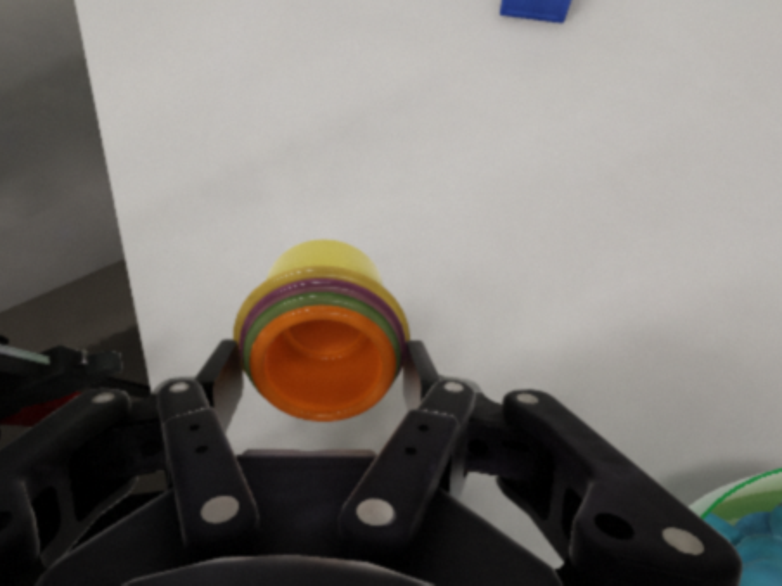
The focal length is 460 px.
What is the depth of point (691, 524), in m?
0.08
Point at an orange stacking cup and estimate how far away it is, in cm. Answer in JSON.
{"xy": [301, 346], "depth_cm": 19.0}
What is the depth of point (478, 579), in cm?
7.0
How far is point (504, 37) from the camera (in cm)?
39.9
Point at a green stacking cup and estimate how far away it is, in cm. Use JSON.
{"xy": [307, 298], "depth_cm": 14.9}
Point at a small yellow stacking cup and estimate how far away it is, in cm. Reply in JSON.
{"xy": [300, 261], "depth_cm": 17.2}
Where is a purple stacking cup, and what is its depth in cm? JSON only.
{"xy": [386, 313], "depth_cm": 15.7}
